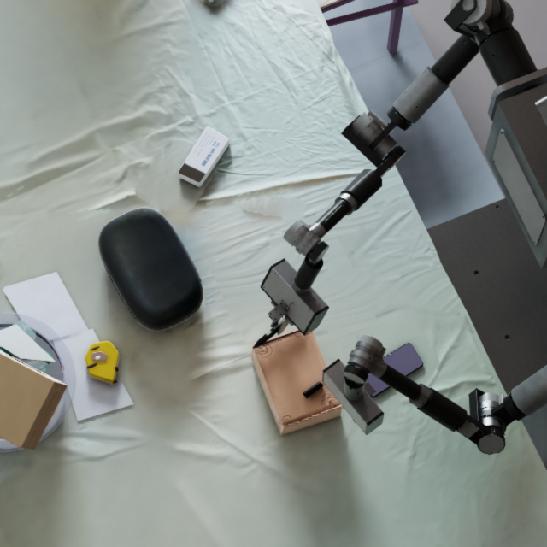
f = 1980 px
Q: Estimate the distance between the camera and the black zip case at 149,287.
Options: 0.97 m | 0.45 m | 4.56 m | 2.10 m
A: 4.56 m
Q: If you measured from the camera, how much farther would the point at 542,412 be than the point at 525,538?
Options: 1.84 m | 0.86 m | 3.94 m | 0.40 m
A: 0.86 m
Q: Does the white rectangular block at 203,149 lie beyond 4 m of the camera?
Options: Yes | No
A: Yes
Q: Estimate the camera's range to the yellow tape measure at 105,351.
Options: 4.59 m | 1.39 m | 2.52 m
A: 4.59 m
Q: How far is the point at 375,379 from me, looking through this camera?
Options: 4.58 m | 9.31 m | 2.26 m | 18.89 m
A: 4.58 m
